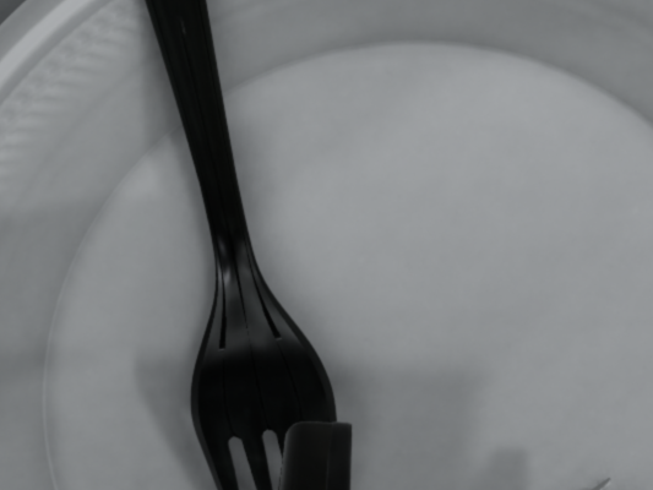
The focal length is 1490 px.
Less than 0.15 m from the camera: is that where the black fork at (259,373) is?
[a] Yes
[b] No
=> [b]
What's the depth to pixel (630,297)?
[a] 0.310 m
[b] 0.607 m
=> [a]
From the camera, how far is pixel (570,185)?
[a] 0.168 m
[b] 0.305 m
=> [b]
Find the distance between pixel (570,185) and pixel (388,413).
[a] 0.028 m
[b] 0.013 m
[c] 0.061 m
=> [c]
